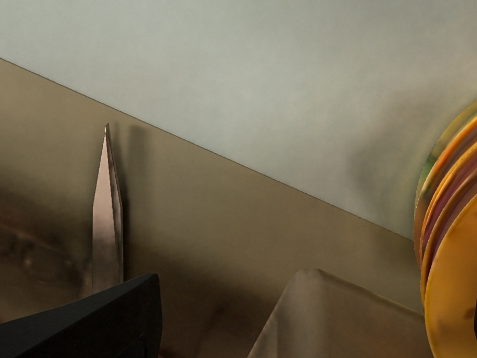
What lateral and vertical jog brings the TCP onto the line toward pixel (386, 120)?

right: 3.4 cm, then up: 0.7 cm

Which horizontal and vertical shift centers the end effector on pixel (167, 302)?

left: 6.2 cm, then down: 8.2 cm

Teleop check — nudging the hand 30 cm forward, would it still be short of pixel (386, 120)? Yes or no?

no

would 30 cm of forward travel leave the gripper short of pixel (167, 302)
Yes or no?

no

